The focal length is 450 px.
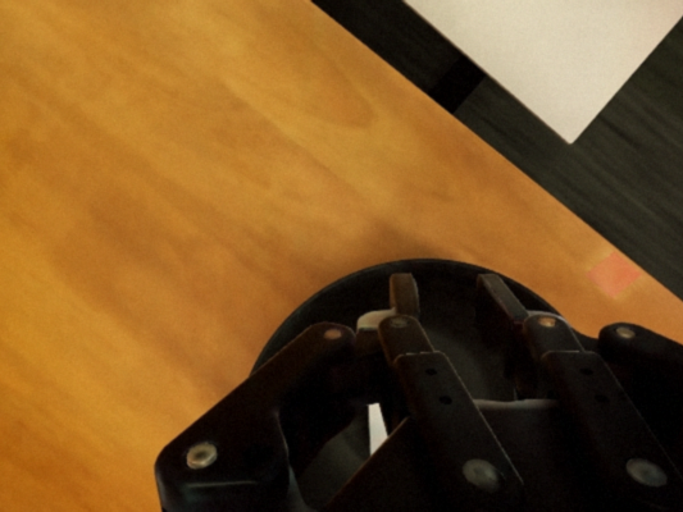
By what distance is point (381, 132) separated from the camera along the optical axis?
0.263 metres

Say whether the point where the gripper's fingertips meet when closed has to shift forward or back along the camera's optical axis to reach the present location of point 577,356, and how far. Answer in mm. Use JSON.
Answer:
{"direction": "back", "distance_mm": 71}

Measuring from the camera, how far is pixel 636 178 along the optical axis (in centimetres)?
97.2

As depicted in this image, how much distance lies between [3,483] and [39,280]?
0.399 feet

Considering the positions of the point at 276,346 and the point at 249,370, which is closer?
the point at 276,346

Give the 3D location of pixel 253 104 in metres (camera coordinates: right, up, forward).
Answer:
(-0.052, 0.090, 0.266)

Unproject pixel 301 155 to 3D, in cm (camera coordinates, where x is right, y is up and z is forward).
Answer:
(-2.3, 6.0, 26.5)

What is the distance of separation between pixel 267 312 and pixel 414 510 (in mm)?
205

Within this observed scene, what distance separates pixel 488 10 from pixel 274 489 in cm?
30.7

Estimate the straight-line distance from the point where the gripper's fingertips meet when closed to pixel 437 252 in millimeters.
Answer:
98

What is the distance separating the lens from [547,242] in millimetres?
259

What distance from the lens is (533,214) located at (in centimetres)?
26.0

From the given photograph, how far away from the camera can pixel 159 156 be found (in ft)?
0.882

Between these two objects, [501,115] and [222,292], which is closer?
[222,292]

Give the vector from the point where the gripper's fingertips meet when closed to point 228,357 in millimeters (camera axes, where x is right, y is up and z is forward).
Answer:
(-105, -44, 99)

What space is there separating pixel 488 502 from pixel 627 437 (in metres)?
0.030

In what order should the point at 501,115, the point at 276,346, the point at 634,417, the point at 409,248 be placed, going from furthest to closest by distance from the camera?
the point at 501,115
the point at 409,248
the point at 276,346
the point at 634,417

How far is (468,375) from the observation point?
0.258 m

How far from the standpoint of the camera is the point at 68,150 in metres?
0.271

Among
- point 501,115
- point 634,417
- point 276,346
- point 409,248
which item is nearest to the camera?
point 634,417

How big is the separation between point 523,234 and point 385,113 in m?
0.109

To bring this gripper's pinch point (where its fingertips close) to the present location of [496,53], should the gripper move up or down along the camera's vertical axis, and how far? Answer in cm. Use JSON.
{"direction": "up", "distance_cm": 14.7}

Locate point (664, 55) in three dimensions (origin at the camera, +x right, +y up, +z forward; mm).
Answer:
(723, 449, 969)

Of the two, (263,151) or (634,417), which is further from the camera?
(263,151)

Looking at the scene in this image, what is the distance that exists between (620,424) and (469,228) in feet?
0.630

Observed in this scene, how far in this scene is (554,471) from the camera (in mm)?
75

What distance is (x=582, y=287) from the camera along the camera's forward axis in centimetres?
25.8
